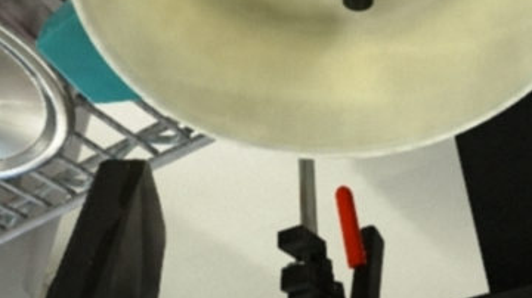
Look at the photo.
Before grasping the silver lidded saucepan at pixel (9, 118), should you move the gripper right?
Nope.
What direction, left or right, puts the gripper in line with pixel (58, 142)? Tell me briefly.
Left.
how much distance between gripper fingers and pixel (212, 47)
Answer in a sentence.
That's about 10.5 cm.
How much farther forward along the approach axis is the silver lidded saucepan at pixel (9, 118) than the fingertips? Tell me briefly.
Roughly 9.0 cm ahead of the tips.
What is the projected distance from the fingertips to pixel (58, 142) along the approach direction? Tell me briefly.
9.0 cm along the approach axis.
